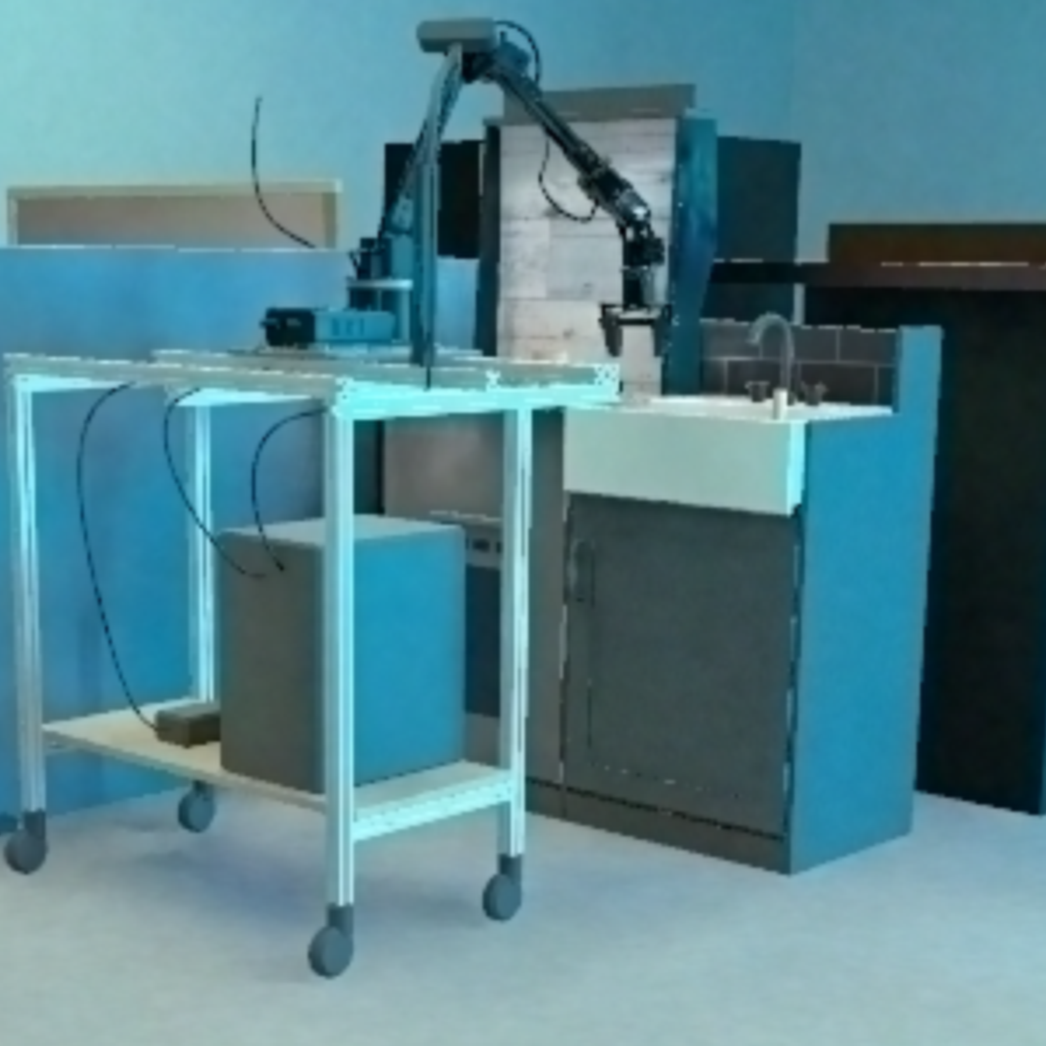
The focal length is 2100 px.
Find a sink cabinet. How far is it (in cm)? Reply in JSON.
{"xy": [722, 694], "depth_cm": 253.1}
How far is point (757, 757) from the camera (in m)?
2.511
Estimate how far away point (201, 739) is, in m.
2.372
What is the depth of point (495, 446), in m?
2.717
